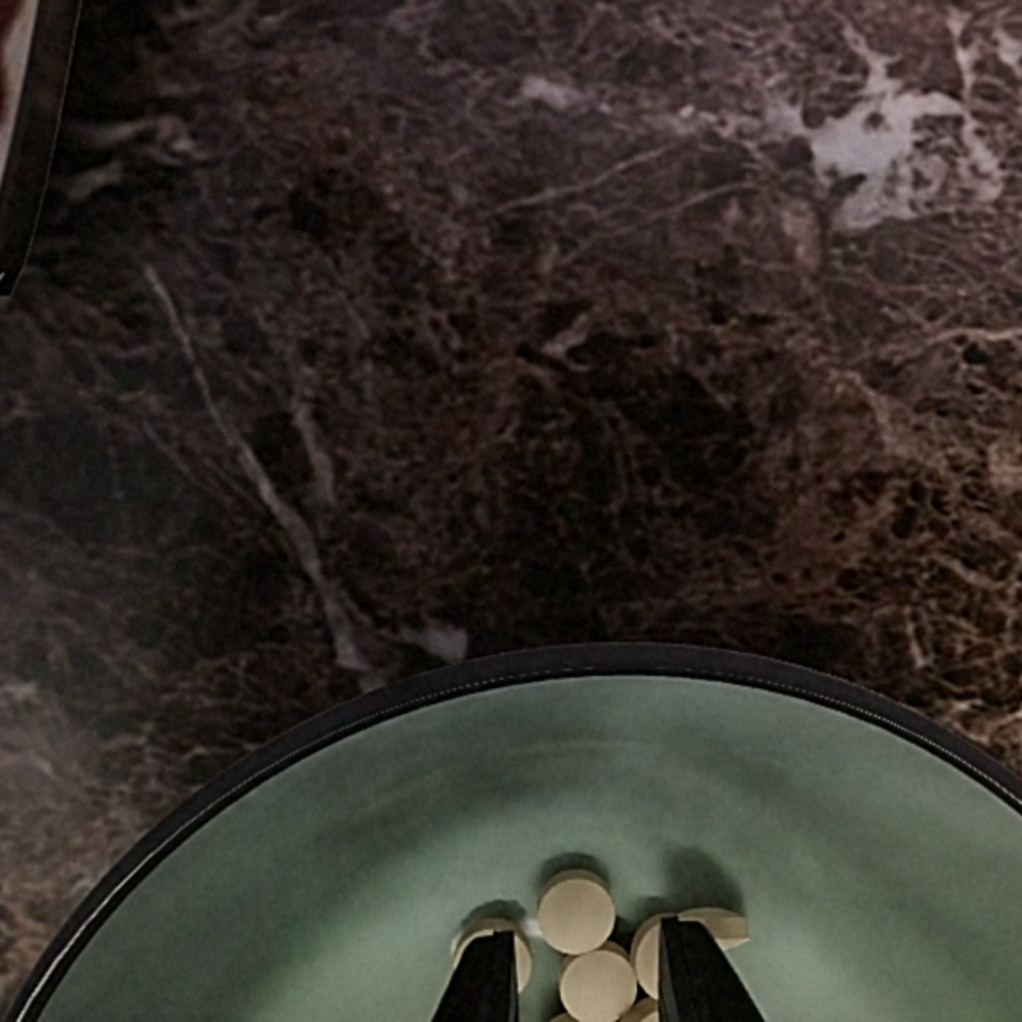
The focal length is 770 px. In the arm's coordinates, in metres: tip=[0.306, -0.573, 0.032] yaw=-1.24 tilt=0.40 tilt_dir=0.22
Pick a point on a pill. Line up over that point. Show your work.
Pill: at (581, 905)
Spot straight below the gripper: (571, 850)
Offset right in the image ≈ 0.001 m
Offset up in the image ≈ -0.007 m
Image right, in the arm's axes = (cos(yaw), sin(yaw)) = (cos(-1.24), sin(-1.24)) = (0.325, -0.946)
Image up, in the arm's axes = (-sin(yaw), cos(yaw)) = (0.946, 0.325)
Move = offset right · image right + offset up · image up = 0.001 · (0.325, -0.946) + (-0.007) · (0.946, 0.325) = (-0.006, -0.003) m
New position = tip + move = (0.306, -0.573) + (-0.006, -0.003) = (0.300, -0.576) m
Distance to move = √((-0.006)² + (-0.003)²) = 0.007 m
Lined up before moving (within 0.02 m)? 0.007 < 0.02, so yes
